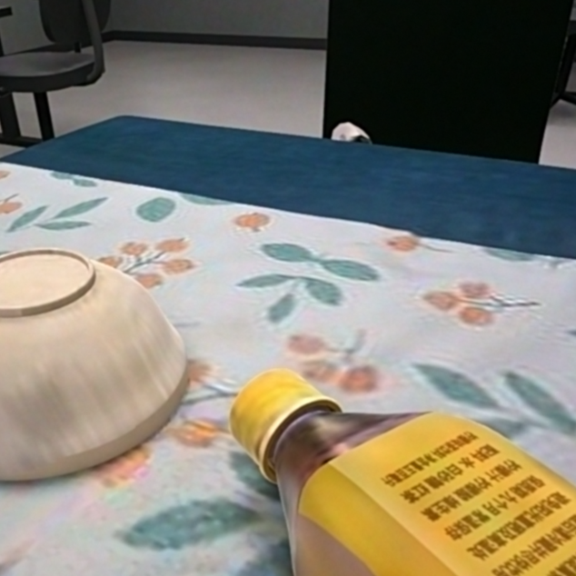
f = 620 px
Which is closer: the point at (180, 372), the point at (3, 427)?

The closer one is the point at (3, 427).

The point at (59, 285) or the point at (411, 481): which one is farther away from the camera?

Farther: the point at (59, 285)

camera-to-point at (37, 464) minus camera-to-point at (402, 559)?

Roughly 0.082 meters.

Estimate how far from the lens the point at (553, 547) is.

Somewhere near 0.127 meters.

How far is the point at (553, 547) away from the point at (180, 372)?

I'd say 0.159 meters.

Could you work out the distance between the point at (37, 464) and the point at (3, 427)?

Looks like 0.018 meters.

